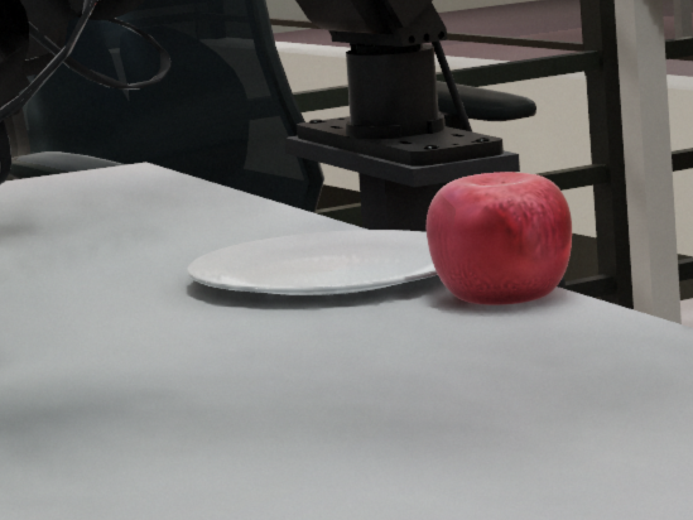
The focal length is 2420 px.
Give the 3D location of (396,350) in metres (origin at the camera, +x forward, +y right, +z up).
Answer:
(1.133, 0.024, -0.042)

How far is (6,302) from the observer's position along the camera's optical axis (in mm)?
1305

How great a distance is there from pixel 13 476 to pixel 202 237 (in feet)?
1.67

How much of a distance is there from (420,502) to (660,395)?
0.554ft

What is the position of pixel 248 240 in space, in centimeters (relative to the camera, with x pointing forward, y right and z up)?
(143.9, -5.8, 1.2)

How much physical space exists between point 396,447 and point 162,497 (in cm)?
10.3

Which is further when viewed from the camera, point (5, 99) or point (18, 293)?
point (18, 293)

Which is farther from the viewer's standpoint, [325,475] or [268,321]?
[268,321]

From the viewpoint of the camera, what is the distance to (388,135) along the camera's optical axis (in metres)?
1.68

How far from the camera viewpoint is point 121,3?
1.04 meters

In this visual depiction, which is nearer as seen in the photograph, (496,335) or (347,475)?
(347,475)

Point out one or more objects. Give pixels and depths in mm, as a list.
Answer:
- red apple (523,248): 1194 mm
- white plate (352,266): 1318 mm

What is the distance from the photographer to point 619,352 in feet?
3.60

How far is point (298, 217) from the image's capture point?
1.50 m

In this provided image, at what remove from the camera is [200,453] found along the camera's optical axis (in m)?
0.98

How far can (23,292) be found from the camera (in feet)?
4.36

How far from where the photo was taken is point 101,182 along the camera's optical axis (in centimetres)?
170.1

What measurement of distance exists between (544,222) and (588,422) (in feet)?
0.75
